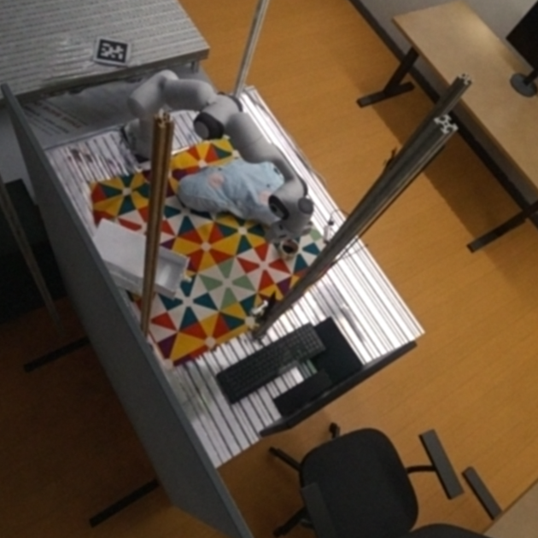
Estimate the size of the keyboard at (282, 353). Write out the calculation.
Real size ≈ 45.5 cm
Edges: (223, 389), (316, 333)
Apparent size = √((316 − 223)² + (389 − 333)²) = 109 px
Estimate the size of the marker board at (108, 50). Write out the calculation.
Real size ≈ 18.2 cm
Edges: (94, 48), (129, 55)
Apparent size = √((129 − 94)² + (55 − 48)²) = 36 px
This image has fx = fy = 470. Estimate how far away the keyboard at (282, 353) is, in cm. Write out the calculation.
Distance = focal length × real size / apparent size = 470 × 45.5 / 109 = 196.2 cm
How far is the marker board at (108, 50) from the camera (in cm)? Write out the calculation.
Distance = focal length × real size / apparent size = 470 × 18.2 / 36 = 237.6 cm
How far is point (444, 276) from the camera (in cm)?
318.9
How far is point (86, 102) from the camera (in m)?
2.61
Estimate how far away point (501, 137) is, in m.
2.80
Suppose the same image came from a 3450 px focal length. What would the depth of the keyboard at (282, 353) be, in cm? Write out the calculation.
Distance = focal length × real size / apparent size = 3450 × 45.5 / 109 = 1440.1 cm
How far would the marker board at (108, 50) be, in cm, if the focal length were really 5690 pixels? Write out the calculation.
Distance = focal length × real size / apparent size = 5690 × 18.2 / 36 = 2876.6 cm
